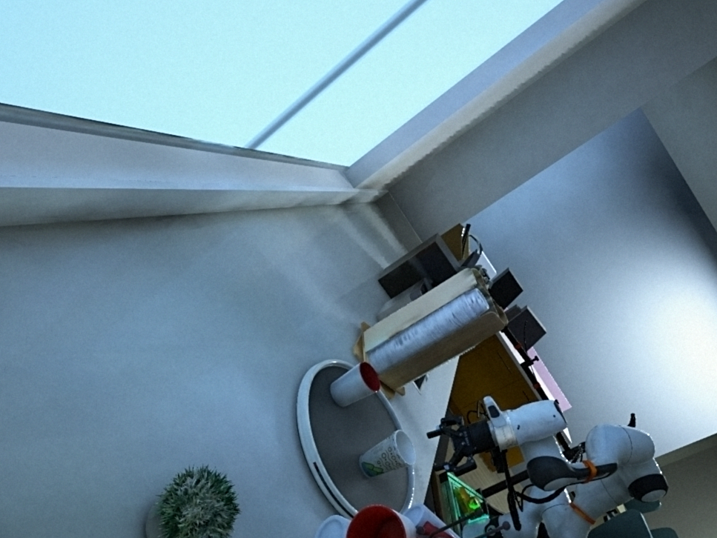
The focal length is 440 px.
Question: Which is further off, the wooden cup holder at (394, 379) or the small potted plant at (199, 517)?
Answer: The wooden cup holder.

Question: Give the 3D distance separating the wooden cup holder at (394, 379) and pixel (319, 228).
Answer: ~70.2 cm.

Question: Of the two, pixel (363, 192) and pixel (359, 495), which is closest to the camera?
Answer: Pixel (359, 495).

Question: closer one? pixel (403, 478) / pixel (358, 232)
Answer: Pixel (403, 478).

